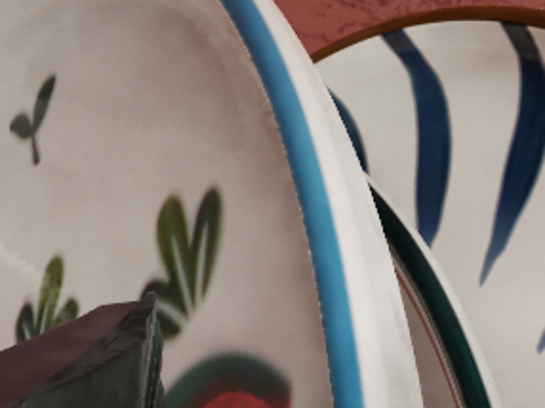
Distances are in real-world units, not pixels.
the spot at pixel (492, 81) to the spot at pixel (281, 187) dist: 8.1 cm
the spot at pixel (195, 389)/the spot at pixel (96, 10) farther from lens: the spot at pixel (96, 10)
camera depth of the spot at pixel (492, 81): 16.9 cm
Euclidean distance the spot at pixel (181, 243) to the spot at pixel (103, 8): 4.6 cm
farther-by the spot at pixel (469, 143) vs the spot at pixel (103, 8): 2.4 cm
the spot at pixel (181, 243) distance to camera: 11.9 cm
the spot at pixel (195, 389) to the spot at pixel (96, 10) straight line: 6.6 cm
the spot at pixel (281, 187) distance from viewpoint: 9.9 cm
